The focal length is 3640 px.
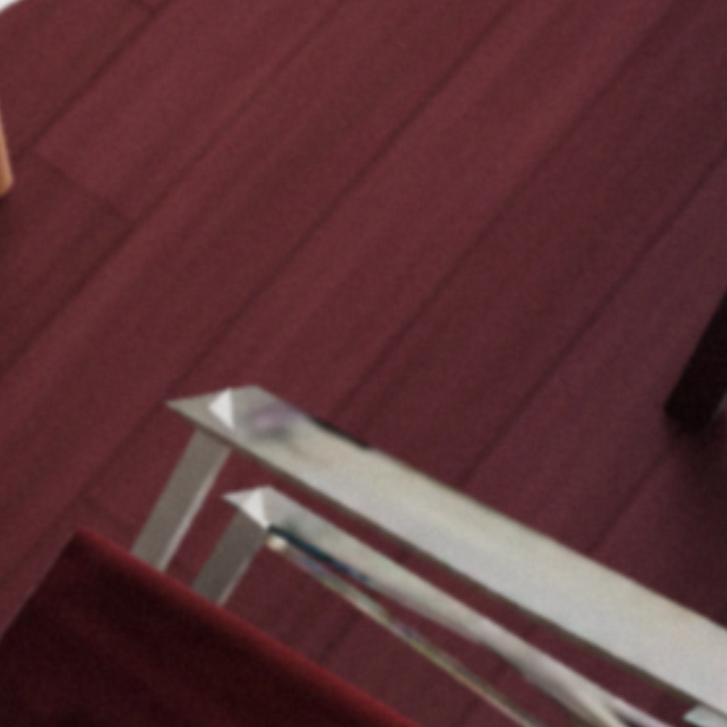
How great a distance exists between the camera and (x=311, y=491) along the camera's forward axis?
258.0 centimetres

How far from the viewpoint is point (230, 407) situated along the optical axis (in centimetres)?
259.1

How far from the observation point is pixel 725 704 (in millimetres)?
2550

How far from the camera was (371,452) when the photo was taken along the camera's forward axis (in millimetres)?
2596

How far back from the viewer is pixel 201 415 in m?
2.583

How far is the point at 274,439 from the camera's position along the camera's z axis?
2.586m
